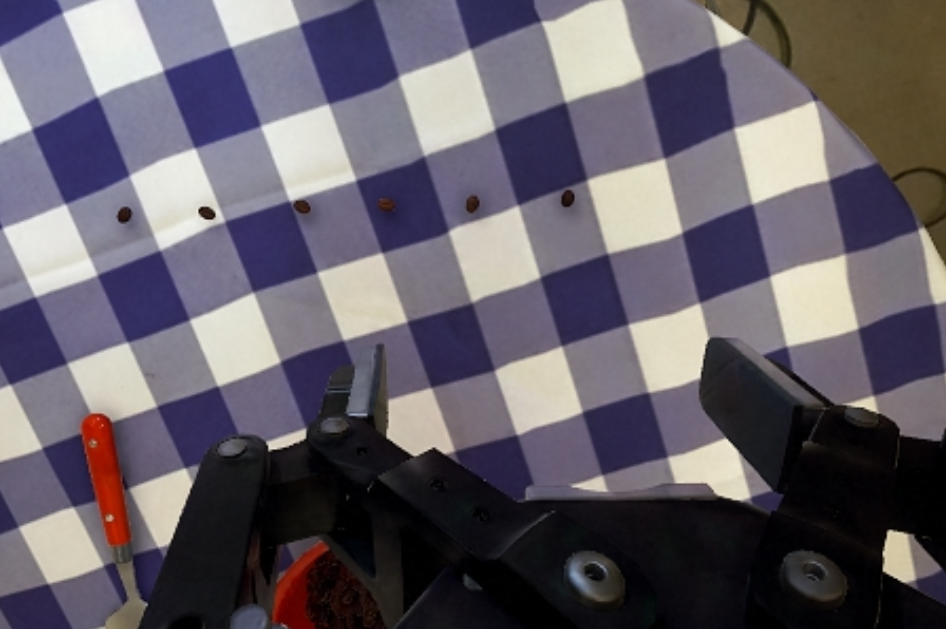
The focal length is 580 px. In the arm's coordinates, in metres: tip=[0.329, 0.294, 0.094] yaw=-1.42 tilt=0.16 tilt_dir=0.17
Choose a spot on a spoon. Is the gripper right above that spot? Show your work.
Spoon: pixel (115, 511)
Going straight down, the gripper lands at: (478, 264)
Gap right in the picture: about -0.227 m
Gap up in the picture: about -0.145 m
Picture right, in the arm's axes = (cos(yaw), sin(yaw)) = (cos(-1.42), sin(-1.42)) = (0.150, -0.989)
Picture up, in the arm's axes = (-sin(yaw), cos(yaw)) = (0.989, 0.150)
Move = gap right * picture right + gap up * picture up = -0.227 * (0.150, -0.989) + (-0.145) * (0.989, 0.150) = (-0.177, 0.203) m
New position = tip + move = (0.329, 0.294) + (-0.177, 0.203) = (0.152, 0.497) m
Length of the move = sqrt((-0.177)^2 + 0.203^2) = 0.269 m
Lined up (within 0.02 m)? 0.269 >= 0.02, so no
